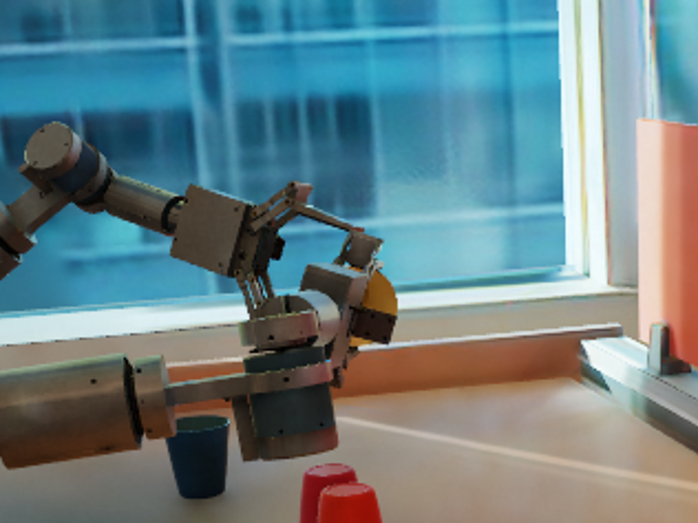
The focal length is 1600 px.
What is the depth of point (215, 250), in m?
1.703
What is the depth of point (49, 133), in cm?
172.7
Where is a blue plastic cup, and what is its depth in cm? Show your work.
Position in the image: (195, 477)
Endpoints: (170, 456), (227, 456)
Apparent size = 227 - 170 = 57 px
True size: about 6.4 cm
Depth = focal length * true size / apparent size = 1600 * 6.4 / 57 = 179.6 cm
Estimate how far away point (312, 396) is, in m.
1.155
